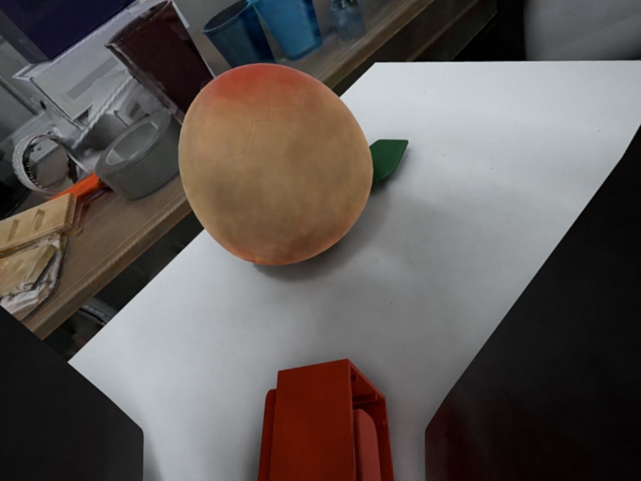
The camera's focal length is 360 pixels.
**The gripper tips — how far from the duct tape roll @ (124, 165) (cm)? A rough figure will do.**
42 centimetres from the fingertips.

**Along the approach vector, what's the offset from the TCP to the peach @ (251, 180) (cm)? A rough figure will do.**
3 centimetres or so.

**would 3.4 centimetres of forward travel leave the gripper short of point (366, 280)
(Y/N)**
Y

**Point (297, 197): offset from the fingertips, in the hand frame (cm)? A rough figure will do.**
Move 0 centimetres right, 6 centimetres up and 3 centimetres forward.

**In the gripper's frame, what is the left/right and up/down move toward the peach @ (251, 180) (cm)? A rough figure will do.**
The sideways and vertical offset from the gripper's axis to the peach @ (251, 180) is 1 centimetre left and 7 centimetres up.

